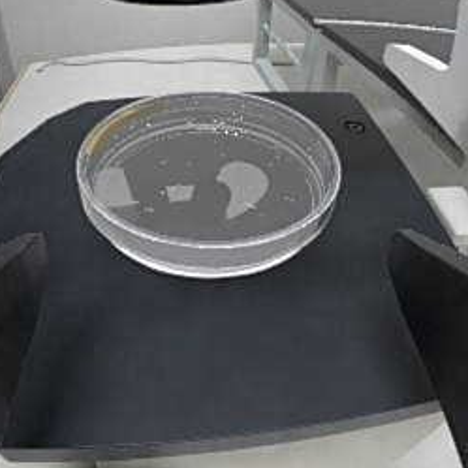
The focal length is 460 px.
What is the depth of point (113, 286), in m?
0.141
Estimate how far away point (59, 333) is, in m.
0.129
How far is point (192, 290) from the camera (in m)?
0.140
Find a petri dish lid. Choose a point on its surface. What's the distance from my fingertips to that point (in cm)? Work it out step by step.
Where the fingertips would meet: pixel (221, 250), depth ~ 11.1 cm
Petri dish lid: pixel (188, 173), depth ~ 14.9 cm
Forward = object depth - fingertip depth = 14.9 - 11.1 = 3.8 cm
Right of the fingertips ~ -0.9 cm
Down from the fingertips ~ -2.6 cm
Total distance = sqrt(forward**2 + right**2 + down**2) = sqrt(3.8**2 + (-0.9)**2 + (-2.6)**2) = 4.7 cm
